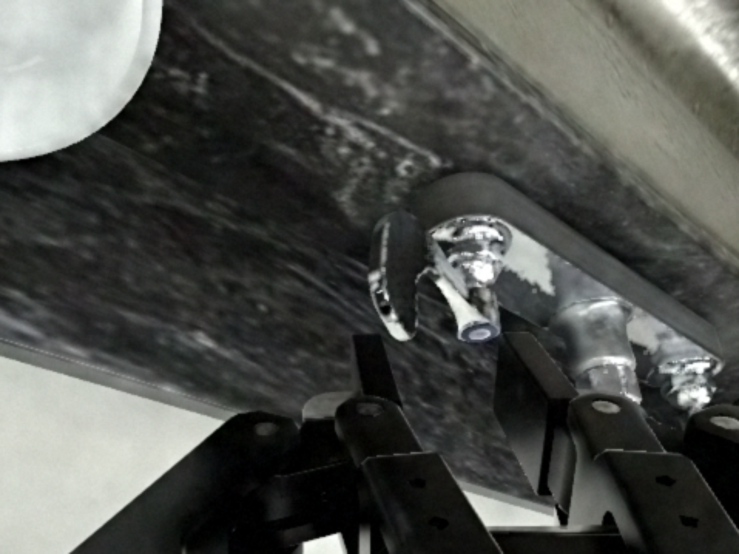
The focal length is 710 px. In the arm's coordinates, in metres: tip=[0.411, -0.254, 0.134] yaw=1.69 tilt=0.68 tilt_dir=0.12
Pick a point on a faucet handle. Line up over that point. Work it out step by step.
Faucet handle: at (397, 295)
Spot straight below the gripper: (396, 6)
Error right in the image ~ -0.004 m
Error up in the image ~ -0.023 m
Image right, in the arm's axes = (cos(yaw), sin(yaw)) = (cos(1.69), sin(1.69)) = (-0.119, 0.993)
Image up, in the arm's axes = (-sin(yaw), cos(yaw)) = (-0.993, -0.119)
Move = error right * image right + error up * image up = -0.004 * (-0.119, 0.993) + (-0.023) * (-0.993, -0.119) = (0.023, -0.001) m
Target = tip + move = (0.411, -0.254) + (0.023, -0.001) = (0.434, -0.255) m
Length of the move = sqrt(0.023**2 + (-0.001)**2) = 0.023 m
Already lined up (within 0.02 m)? 0.023 >= 0.02, so no
